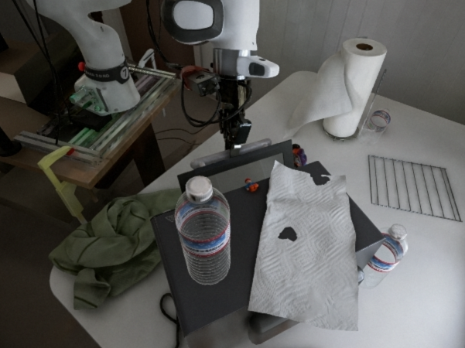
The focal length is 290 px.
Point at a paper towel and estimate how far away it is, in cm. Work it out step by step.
Position in the image: (299, 276)
Opposite edges: (260, 237), (354, 253)
Apparent size = sqrt((354 - 260)^2 + (253 - 237)^2) = 95 px
Physical size ≈ 15.1 cm
Depth = focal length * physical size / apparent size = 290 * 15.1 / 95 = 46.1 cm
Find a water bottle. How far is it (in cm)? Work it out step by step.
Position in the image: (200, 247)
Opposite edges: (178, 236), (229, 235)
Apparent size = sqrt((229 - 178)^2 + (236 - 235)^2) = 51 px
Physical size ≈ 6.0 cm
Depth = focal length * physical size / apparent size = 290 * 6.0 / 51 = 34.1 cm
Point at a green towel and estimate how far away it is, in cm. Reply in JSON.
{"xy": [113, 252], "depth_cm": 59.8}
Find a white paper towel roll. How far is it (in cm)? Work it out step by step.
Position in the image: (343, 105)
Opposite edges: (314, 82), (364, 108)
Apparent size = sqrt((364 - 314)^2 + (108 - 82)^2) = 56 px
Physical size ≈ 17.6 cm
Depth = focal length * physical size / apparent size = 290 * 17.6 / 56 = 91.1 cm
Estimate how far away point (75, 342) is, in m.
1.189
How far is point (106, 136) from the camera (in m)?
0.878
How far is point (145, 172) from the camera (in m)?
1.145
